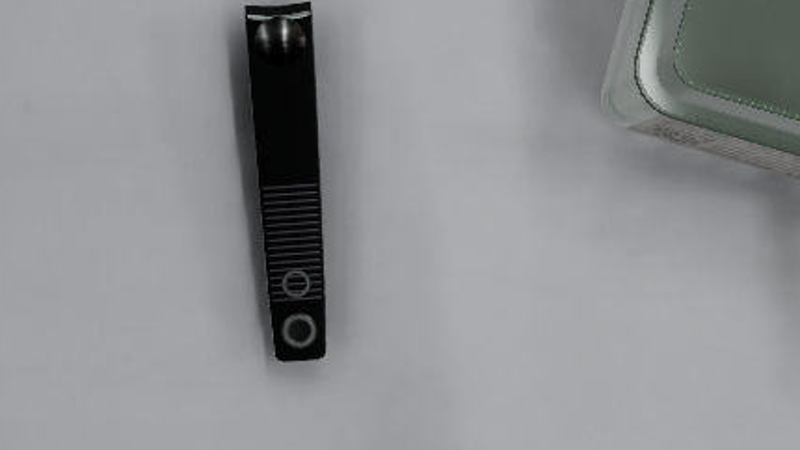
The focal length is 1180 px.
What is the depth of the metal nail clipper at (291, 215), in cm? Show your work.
True size ≈ 5.6 cm
Edges: (277, 5), (301, 360)
Size in the image = √((301 − 277)² + (360 − 5)²) = 356 px
Depth = focal length × true size ÷ size in the image = 1180 × 5.6 ÷ 356 = 18.6 cm
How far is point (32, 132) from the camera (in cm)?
19.5
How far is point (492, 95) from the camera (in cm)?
19.6
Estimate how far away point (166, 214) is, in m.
0.193
